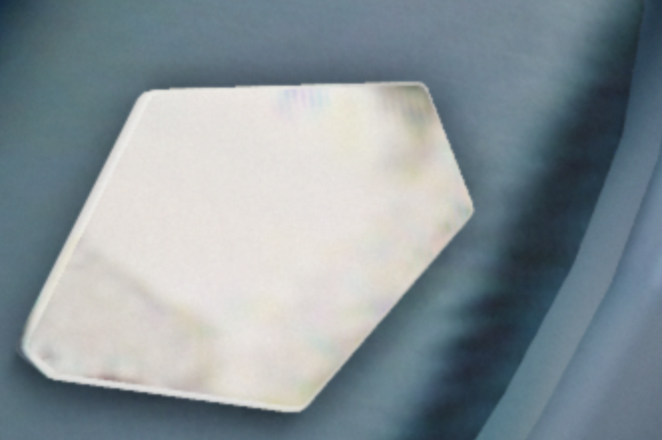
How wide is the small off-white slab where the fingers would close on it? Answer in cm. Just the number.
8.4
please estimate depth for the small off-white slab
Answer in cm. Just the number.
107.6
